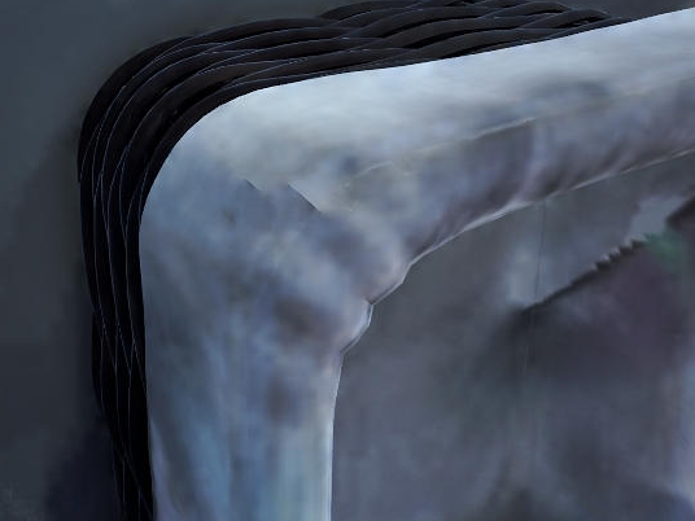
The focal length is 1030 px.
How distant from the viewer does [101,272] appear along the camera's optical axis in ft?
0.643

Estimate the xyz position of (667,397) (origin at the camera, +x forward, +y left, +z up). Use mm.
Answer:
(257, -79, -34)

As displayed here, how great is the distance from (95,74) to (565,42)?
8.8 cm

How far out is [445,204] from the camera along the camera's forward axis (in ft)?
0.448

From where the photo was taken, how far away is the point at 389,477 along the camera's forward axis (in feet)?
0.891

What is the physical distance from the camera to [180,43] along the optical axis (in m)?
0.198

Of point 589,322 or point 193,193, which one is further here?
point 589,322

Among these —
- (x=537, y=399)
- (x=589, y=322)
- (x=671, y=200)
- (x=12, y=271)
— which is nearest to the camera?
(x=12, y=271)

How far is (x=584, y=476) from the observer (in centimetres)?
28.5

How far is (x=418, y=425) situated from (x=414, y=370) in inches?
0.73

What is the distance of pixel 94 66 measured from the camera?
0.194 meters

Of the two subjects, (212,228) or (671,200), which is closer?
(212,228)

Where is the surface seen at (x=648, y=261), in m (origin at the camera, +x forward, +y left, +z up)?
(0.244, -0.071, 0.000)

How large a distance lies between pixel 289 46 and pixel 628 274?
109 mm

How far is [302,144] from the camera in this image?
5.23 inches

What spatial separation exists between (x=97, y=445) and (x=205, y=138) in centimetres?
11.4

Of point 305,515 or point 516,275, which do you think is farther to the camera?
point 516,275

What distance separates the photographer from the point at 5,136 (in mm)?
190

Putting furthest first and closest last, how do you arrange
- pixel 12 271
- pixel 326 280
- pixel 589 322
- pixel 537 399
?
pixel 537 399 → pixel 589 322 → pixel 12 271 → pixel 326 280

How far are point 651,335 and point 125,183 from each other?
0.140m

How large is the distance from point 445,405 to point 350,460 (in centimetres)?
3.1

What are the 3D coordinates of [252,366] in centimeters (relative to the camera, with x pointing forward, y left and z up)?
(13.0, 1.2, -1.3)

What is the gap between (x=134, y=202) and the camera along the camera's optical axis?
17.2cm
